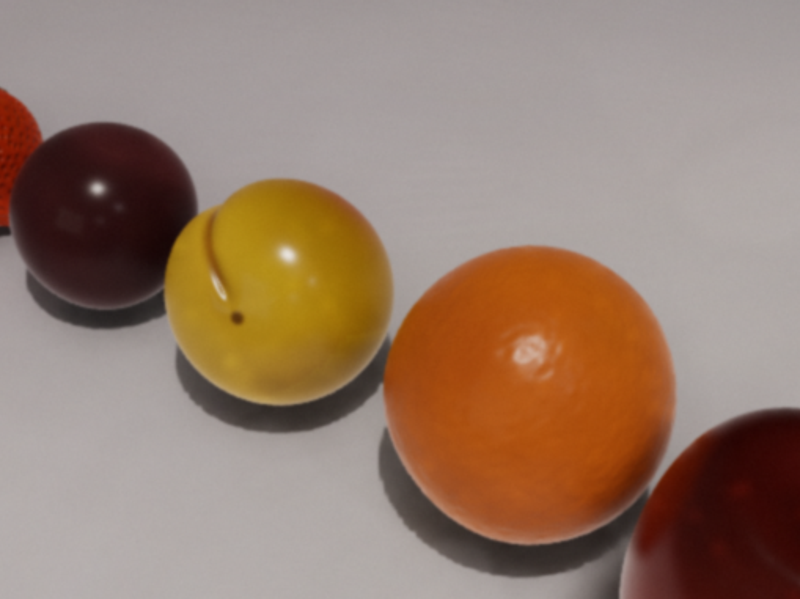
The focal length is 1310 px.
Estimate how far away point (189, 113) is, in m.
0.454
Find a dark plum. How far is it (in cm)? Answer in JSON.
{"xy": [88, 184], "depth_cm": 35.2}
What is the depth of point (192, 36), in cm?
48.6
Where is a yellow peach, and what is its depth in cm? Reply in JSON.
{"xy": [234, 301], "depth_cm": 32.3}
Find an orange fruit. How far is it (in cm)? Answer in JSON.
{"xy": [541, 448], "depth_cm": 28.6}
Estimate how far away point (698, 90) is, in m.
0.469
